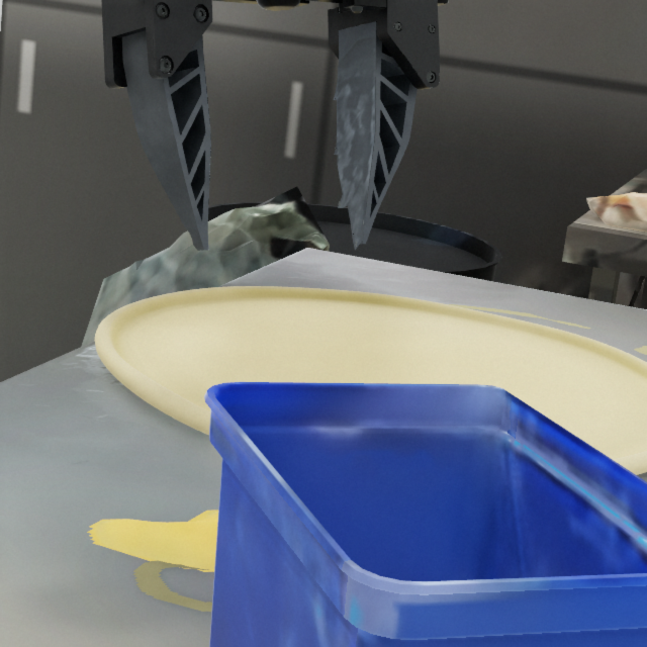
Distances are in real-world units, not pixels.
As the crow flies, point (183,238) to point (148,70) is 1.231 metres.
Of point (578,509) and point (321,226), the lower depth value goes to point (578,509).
Straight-line distance, point (324,521) to point (578,509): 0.082 metres.
Between point (369,533) and point (183,238), the one that comes first in depth is point (369,533).
The distance between the camera and point (324,521) comes out to 0.474 metres.
The estimated distance from point (321,226) to point (547,539) is 1.681 metres.
Along the camera's viewing axis, point (547,539) is 0.455 metres out.
